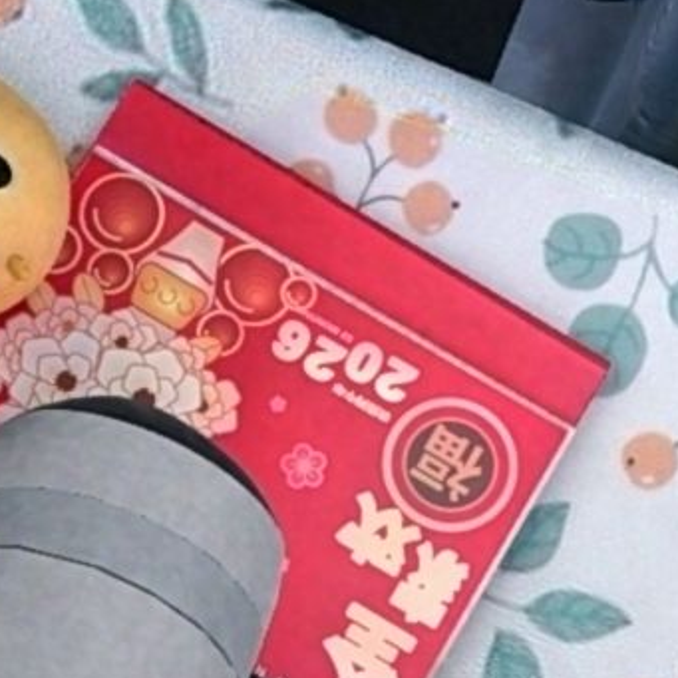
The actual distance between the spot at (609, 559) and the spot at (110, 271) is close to 8 inches.
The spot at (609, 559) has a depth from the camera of 33 inches.
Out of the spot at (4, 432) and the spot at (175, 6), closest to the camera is the spot at (4, 432).
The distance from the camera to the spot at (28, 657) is 21 inches.
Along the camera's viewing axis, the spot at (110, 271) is 32 inches out.
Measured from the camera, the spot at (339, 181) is 33 inches away.
